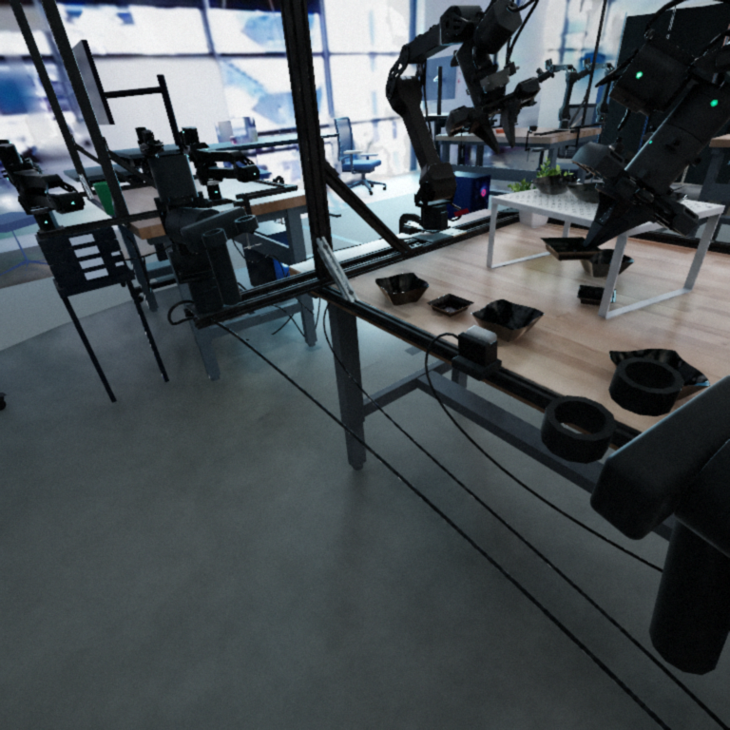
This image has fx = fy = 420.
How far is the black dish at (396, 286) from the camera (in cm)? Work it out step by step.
True size ≈ 8.9 cm
Edge pixels: (383, 293), (428, 284)
Size in pixels = √((428 − 383)² + (293 − 284)²) = 46 px
Distance from the camera = focal length × true size ÷ size in pixels = 420 × 8.9 ÷ 46 = 81.3 cm
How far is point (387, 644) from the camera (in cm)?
101.0
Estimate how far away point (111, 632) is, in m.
1.075
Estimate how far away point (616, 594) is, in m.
1.074
